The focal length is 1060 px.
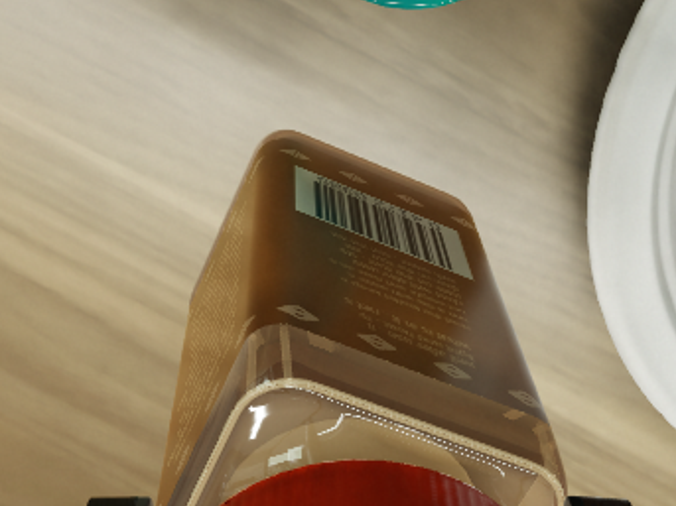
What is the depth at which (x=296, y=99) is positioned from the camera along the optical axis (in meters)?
0.270

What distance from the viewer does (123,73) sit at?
0.868 ft

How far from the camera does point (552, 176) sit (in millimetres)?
283

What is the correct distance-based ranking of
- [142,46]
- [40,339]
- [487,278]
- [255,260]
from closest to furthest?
1. [255,260]
2. [487,278]
3. [142,46]
4. [40,339]

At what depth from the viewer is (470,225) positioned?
0.183 metres

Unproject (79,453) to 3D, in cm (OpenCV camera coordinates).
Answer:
(-7.8, 6.1, 31.6)

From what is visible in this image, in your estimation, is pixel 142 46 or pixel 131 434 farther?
pixel 131 434

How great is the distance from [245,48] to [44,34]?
50mm

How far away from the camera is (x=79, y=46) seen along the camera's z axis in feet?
0.856

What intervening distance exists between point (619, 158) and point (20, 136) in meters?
0.151

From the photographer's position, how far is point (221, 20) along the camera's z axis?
10.23 inches

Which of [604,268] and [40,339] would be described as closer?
[604,268]

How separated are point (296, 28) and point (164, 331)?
9.4cm

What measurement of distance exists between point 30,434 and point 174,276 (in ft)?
0.228

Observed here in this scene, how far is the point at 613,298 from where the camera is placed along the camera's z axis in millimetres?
275

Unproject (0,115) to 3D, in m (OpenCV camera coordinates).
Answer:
(-0.086, -0.035, 0.268)

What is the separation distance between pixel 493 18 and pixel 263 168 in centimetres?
11.4

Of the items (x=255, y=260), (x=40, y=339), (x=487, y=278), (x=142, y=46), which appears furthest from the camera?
(x=40, y=339)

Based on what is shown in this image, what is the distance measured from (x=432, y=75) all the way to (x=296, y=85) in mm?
34

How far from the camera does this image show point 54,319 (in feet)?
0.967

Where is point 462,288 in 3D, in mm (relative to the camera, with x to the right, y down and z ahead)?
(18, 5, 157)

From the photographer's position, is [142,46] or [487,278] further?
[142,46]

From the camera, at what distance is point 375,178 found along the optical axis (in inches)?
7.18
